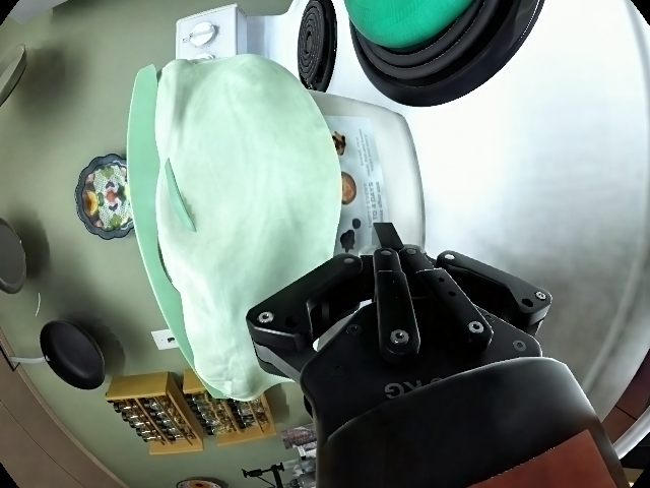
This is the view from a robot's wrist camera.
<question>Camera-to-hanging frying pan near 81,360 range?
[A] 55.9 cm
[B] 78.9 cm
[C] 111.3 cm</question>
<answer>A</answer>
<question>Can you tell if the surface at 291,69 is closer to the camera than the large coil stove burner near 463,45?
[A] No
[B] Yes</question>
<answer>A</answer>
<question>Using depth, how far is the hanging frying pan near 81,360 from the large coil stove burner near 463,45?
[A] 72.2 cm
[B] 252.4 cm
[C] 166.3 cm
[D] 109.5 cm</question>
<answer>D</answer>
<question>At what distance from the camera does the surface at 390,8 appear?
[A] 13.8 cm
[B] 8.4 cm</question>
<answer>A</answer>
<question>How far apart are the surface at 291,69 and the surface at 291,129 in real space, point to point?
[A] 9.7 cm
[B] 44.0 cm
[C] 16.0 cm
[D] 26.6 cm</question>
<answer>B</answer>
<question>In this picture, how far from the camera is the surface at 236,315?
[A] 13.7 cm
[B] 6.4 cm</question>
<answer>A</answer>
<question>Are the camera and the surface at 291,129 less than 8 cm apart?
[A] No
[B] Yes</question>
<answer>A</answer>
